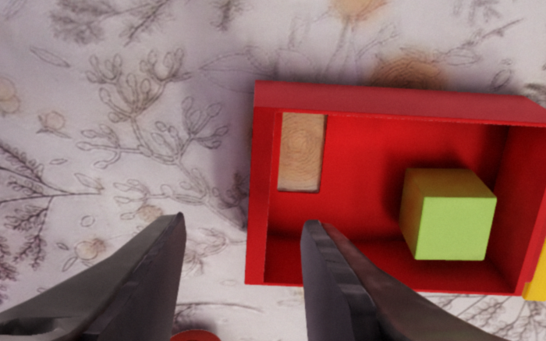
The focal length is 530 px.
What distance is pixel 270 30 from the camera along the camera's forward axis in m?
0.180

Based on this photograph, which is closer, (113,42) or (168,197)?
(113,42)

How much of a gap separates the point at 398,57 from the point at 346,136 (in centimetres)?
3.3

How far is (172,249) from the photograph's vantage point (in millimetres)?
129

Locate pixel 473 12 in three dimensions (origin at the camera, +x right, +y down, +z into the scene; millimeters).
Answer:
(68, -54, 179)

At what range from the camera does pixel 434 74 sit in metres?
0.188

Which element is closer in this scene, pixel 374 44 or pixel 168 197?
pixel 374 44

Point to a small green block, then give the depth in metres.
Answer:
(437, 197), 0.176 metres

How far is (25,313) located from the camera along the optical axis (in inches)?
3.05

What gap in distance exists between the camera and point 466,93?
18.7cm

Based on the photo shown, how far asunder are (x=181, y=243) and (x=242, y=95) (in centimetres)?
6.8

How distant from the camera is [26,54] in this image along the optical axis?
0.597 feet

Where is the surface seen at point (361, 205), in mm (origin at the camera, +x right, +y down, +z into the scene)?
(34, 14, 205)

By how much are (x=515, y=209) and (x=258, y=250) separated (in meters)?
0.092

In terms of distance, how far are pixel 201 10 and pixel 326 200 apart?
0.083 m

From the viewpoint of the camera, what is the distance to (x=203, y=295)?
0.732 ft

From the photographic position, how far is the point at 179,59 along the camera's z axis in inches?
7.24
